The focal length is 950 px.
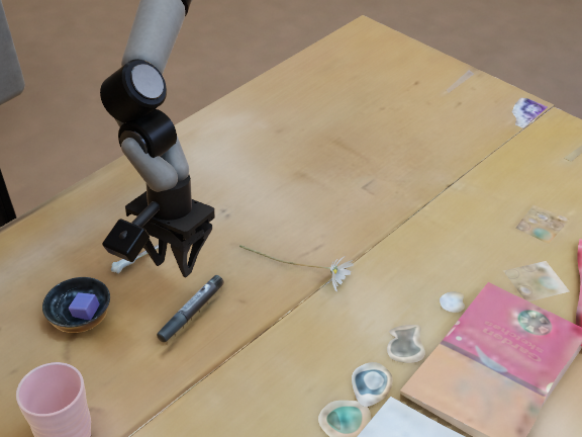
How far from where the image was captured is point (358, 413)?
119.2 centimetres

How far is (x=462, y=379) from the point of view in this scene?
1202mm

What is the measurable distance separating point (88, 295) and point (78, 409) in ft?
0.773

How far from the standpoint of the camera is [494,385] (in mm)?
1192

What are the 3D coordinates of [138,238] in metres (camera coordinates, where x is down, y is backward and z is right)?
(0.024, -1.165, -0.186)

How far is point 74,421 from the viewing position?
1.122m

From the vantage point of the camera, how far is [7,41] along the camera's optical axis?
4.787 feet

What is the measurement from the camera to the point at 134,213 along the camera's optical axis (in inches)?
48.58

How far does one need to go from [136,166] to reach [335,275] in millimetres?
342

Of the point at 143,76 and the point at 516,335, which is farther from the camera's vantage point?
the point at 516,335

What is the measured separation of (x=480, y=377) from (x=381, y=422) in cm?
15.2

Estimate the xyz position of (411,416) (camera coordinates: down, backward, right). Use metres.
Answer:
(0.241, -1.147, 0.147)

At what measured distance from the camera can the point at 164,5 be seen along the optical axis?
1.213 metres

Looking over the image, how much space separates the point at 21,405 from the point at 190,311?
28.4 centimetres

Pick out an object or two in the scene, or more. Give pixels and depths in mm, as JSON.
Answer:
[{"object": "pink plastic cup", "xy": [58, 400], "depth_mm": 1184}, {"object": "dark grey sticker", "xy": [405, 343], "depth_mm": 1271}, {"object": "pink book", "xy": [523, 355], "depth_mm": 1224}, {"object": "blue ring sticker", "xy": [380, 381], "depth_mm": 1226}, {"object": "purple block", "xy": [86, 307], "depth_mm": 1301}, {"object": "dark grey marker", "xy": [216, 281], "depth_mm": 1348}]

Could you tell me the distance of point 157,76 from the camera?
116.3 cm

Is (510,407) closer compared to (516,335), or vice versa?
(510,407)
